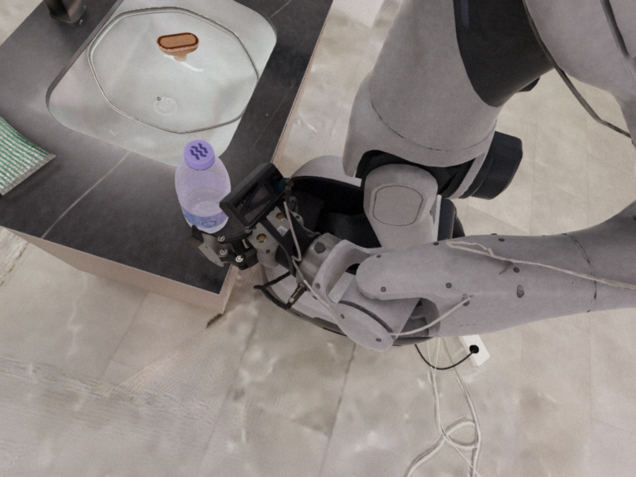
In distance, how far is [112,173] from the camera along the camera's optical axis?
0.530 metres

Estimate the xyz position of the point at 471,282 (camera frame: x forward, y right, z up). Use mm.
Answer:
(305, 144, -42)

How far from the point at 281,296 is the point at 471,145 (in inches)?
27.92

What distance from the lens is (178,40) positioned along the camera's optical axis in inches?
23.30

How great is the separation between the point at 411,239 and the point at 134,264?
1.899 ft

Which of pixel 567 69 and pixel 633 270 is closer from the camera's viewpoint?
pixel 567 69

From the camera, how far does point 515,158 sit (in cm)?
60.2

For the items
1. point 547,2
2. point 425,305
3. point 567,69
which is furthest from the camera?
point 425,305

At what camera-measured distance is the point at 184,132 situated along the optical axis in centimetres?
60.2

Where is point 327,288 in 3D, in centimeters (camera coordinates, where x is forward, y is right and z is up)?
(39.4, 1.2, -6.0)

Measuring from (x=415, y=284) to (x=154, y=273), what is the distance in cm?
39.1

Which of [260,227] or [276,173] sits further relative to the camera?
[260,227]

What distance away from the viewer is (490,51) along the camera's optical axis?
0.345m

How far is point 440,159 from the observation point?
52.0 cm

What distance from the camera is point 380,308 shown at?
0.335 meters

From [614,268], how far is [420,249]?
166 millimetres

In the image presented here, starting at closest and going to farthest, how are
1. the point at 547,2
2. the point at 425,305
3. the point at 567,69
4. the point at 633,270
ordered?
the point at 547,2 < the point at 567,69 < the point at 633,270 < the point at 425,305

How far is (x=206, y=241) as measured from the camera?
0.388 meters

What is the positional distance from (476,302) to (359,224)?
85.1 centimetres

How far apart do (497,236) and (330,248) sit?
0.573 ft

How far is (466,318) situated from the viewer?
0.325 meters

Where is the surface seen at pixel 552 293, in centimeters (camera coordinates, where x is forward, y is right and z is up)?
(30.0, 21.6, -5.1)

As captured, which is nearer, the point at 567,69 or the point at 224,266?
the point at 567,69
